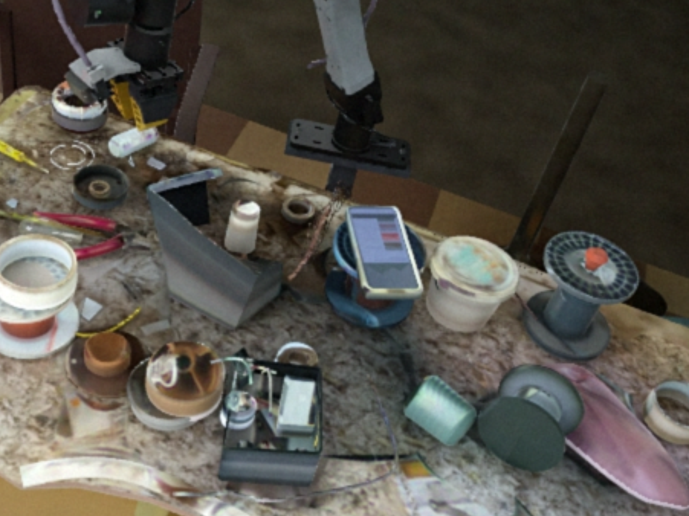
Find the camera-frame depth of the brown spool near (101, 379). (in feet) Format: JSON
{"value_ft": 3.7}
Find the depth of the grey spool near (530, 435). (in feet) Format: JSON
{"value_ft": 3.7}
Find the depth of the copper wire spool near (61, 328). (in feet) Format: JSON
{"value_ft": 3.8}
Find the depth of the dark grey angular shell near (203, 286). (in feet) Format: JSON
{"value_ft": 4.0}
